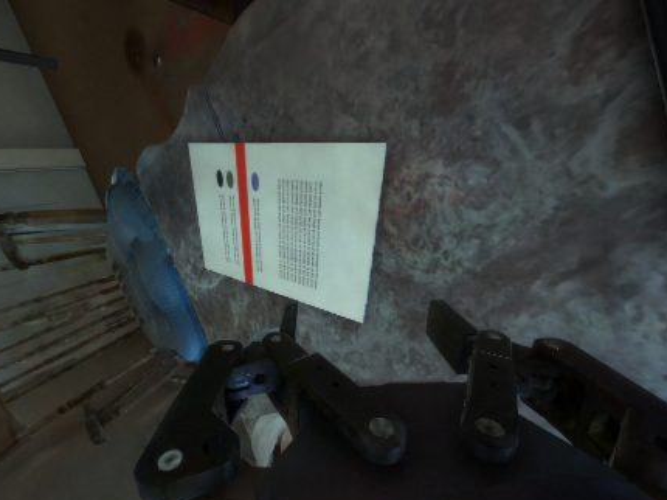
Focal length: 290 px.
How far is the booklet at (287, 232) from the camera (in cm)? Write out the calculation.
Actual size ≈ 15.1 cm
Opposite edges: (287, 142), (287, 296)
Size in pixels = 296 − 142 = 154 px
Depth = focal length × actual size / size in pixels = 290 × 15.1 / 154 = 28.4 cm
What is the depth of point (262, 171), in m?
0.282
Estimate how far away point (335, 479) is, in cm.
6.4
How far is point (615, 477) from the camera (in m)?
0.065
